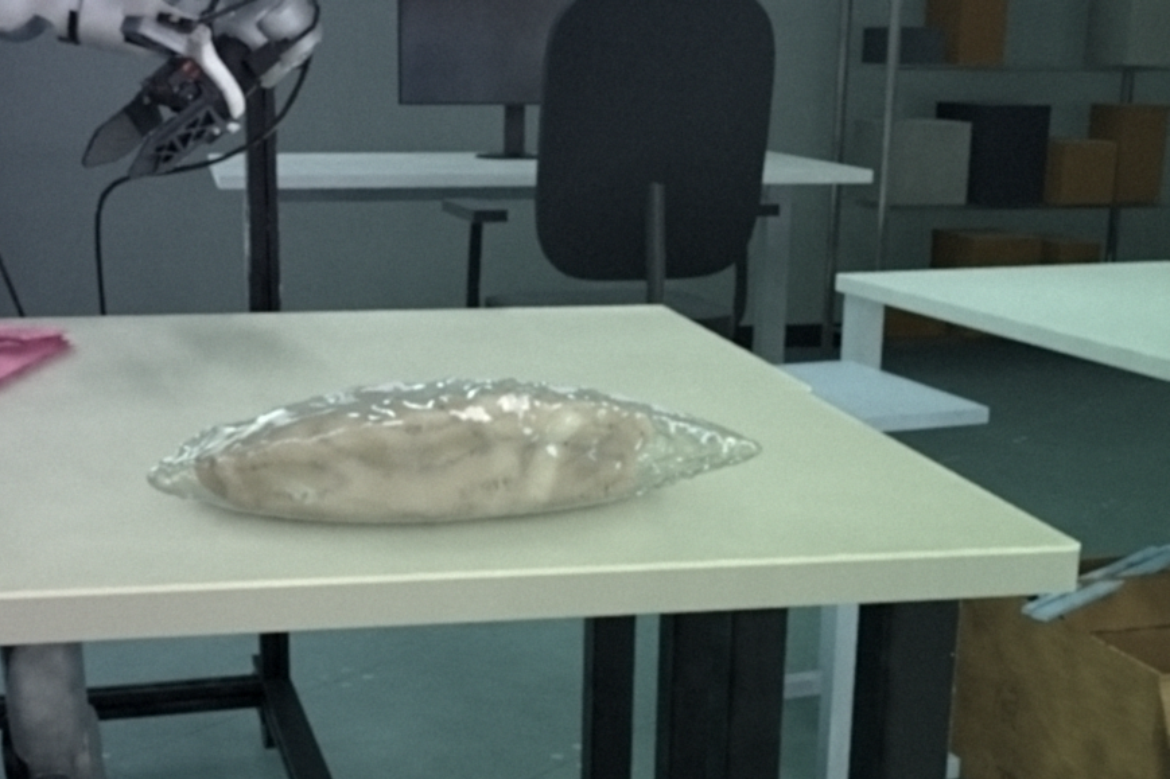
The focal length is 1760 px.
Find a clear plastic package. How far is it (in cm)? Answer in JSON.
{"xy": [482, 432], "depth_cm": 86.6}
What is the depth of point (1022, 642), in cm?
233.0
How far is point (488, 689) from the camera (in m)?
2.849
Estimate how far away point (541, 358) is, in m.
1.341
